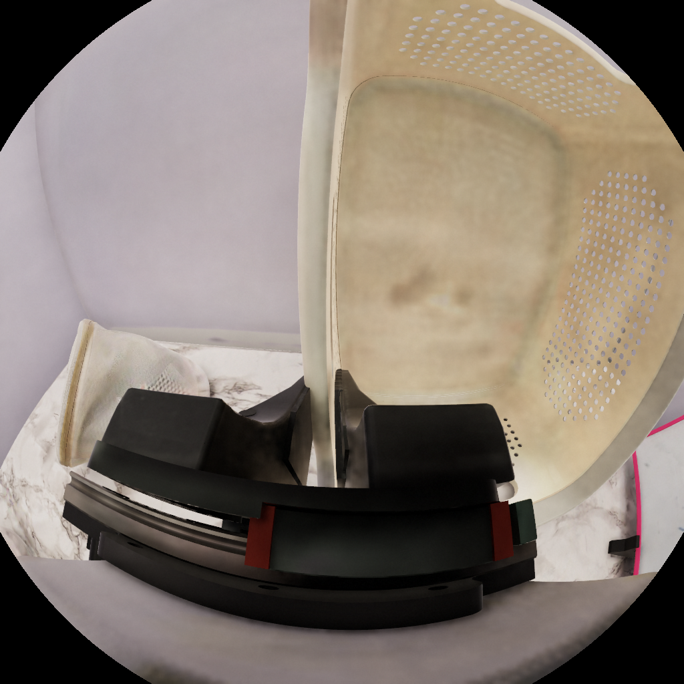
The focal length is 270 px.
Say the depth of the cream laundry basket at 446,229. I need it in cm. A rough figure will do. Return JSON.
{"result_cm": 22}
Depth of the spot at pixel 569,480 from the viewer? I need it in cm. A rough figure will do. Return JSON.
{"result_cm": 18}
Estimate how far from the lens the spot at pixel 220,169 is. I need it in cm. A rough figure will do. Return JSON.
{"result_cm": 26}
nearer the camera? the spot at pixel 175,588 or the spot at pixel 274,363
Return JSON.
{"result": "spot at pixel 175,588"}
I'd like the distance from the camera to the spot at pixel 393,284. I need it in cm. A rough figure will do. Return JSON.
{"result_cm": 25}
